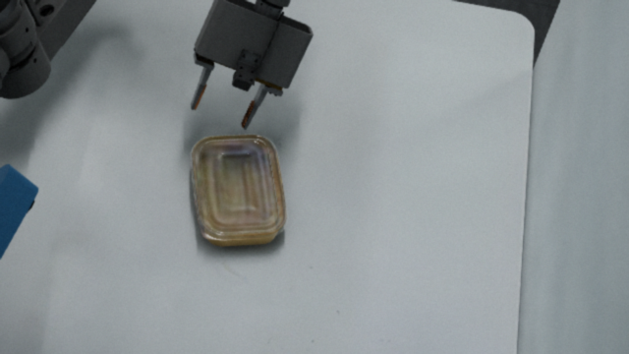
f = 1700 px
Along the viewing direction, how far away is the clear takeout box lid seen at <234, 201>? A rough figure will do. Depth: 2.3 m.
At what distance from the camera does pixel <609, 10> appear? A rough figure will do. 2.1 m or so.
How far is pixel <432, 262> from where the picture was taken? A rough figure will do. 2.4 m.
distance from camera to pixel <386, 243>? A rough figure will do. About 2.4 m.
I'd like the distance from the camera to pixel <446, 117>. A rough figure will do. 2.5 m.
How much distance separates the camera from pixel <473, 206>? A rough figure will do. About 2.4 m from the camera.
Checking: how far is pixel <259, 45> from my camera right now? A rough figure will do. It's 2.3 m away.
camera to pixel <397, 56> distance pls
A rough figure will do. It's roughly 2.6 m from the lens.
